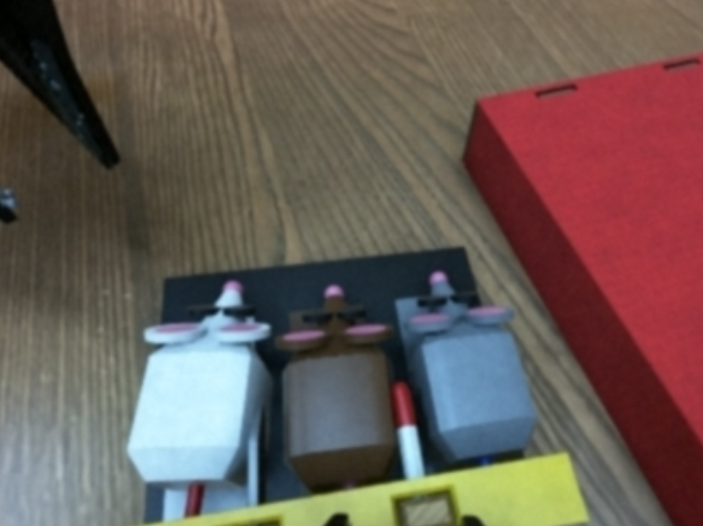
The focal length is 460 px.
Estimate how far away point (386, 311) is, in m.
0.215
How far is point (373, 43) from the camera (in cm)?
32.0
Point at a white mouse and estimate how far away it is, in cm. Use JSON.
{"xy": [218, 383], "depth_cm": 15.3}
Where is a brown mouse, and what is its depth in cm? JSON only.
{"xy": [334, 373], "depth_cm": 15.7}
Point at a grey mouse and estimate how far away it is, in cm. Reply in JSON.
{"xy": [494, 395], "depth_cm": 15.7}
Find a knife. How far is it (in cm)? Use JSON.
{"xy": [254, 497], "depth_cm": 13.6}
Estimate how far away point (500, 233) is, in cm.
24.8
